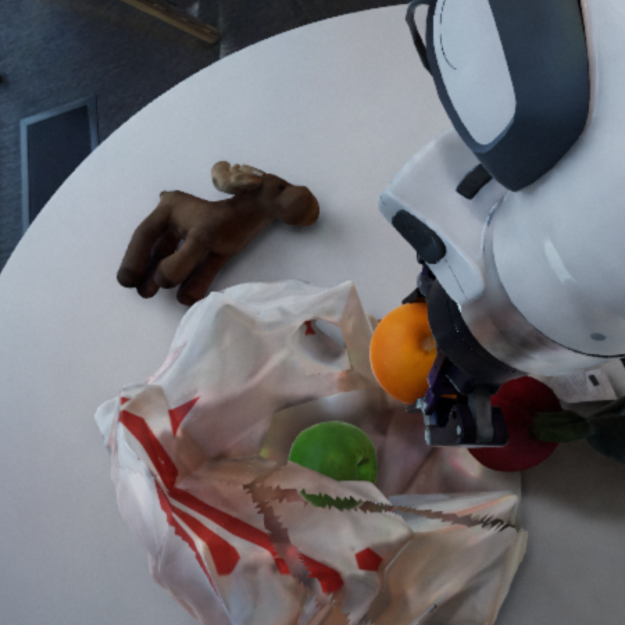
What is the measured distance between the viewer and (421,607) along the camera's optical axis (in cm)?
55.6

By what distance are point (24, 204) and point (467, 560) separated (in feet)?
5.241

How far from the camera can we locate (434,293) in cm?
38.8

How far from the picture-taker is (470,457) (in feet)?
2.047

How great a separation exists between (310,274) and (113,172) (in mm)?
284

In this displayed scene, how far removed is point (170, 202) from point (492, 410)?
0.437m

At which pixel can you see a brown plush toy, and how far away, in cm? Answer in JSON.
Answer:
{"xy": [193, 272], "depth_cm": 70.6}

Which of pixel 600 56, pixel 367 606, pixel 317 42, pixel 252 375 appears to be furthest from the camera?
pixel 317 42

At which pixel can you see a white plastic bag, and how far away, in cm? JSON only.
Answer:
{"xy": [257, 552], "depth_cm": 49.0}

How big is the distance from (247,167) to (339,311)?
22.2 centimetres

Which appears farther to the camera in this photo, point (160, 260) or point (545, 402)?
point (160, 260)

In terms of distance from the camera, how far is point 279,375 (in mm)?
545

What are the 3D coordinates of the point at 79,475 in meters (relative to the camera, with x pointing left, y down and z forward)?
(0.250, 0.175, 0.716)

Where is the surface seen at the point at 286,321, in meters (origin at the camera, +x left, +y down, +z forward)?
(0.021, 0.007, 0.546)

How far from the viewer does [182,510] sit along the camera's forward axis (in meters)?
0.496

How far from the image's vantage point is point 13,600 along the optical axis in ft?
2.298

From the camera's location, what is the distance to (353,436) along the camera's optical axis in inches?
23.22

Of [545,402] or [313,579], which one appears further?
[313,579]

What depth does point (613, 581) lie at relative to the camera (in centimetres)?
58.2
